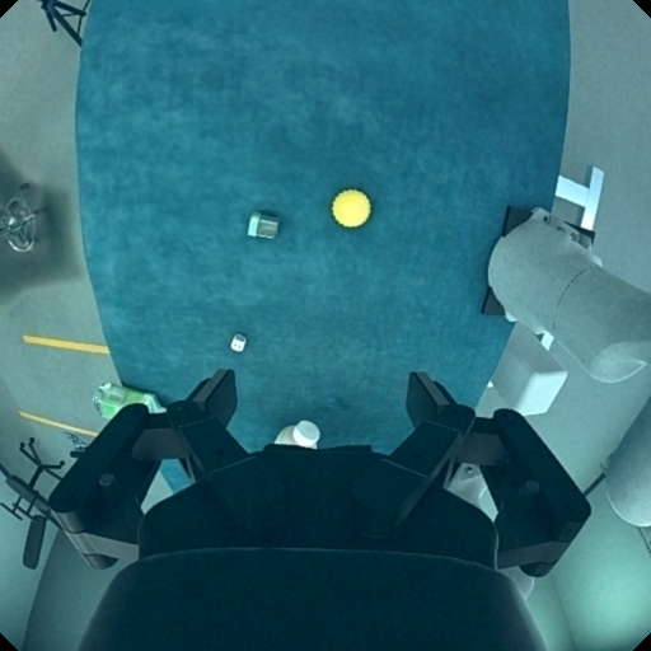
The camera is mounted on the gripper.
In the wrist camera image, what side-to-side and up-down translation aligns the tool tip with the yellow fluted dome @ x=351, y=212 (cm)? Tell me briefly.
Move 3.2 centimeters right and 11.0 centimeters up.
In the image from the wrist camera, what shift lines the gripper up on the surface at x=113, y=116 (cm)? Tell me briefly.
27.4 centimeters left and 26.5 centimeters up, then it's aligned.
What direction, left or right, puts the gripper in line with the surface at x=179, y=182? Tell me briefly.
The surface at x=179, y=182? left.
